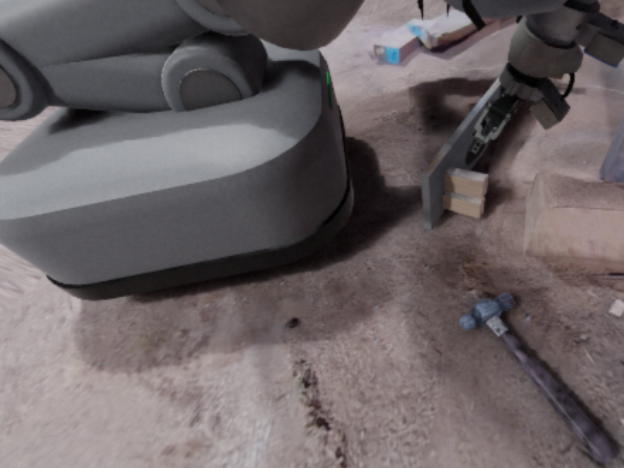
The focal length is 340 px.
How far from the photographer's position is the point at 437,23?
4.078 feet

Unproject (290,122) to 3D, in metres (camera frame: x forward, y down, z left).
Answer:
(0.534, -0.173, 0.026)

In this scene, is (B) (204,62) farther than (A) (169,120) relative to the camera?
No

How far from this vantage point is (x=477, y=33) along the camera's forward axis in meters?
1.163

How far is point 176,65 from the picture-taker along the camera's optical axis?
22.60 inches

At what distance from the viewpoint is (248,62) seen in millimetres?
599

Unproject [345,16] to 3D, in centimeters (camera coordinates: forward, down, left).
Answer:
(18.2, -11.8, -2.0)

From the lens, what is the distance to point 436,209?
64.0cm

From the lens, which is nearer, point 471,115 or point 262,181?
point 262,181

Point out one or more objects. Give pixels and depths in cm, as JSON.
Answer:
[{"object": "ball peen hammer", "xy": [486, 311], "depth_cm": 47.7}]

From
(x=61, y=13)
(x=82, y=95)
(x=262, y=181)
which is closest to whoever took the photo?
(x=262, y=181)

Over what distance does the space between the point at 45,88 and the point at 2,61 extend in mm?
52

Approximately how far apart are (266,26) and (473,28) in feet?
4.413

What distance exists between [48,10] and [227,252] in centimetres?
40.6

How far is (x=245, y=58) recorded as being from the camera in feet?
1.966

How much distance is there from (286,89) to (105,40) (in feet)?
0.855

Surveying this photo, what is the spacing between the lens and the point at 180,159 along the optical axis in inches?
20.78

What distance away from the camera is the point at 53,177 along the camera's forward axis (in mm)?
580
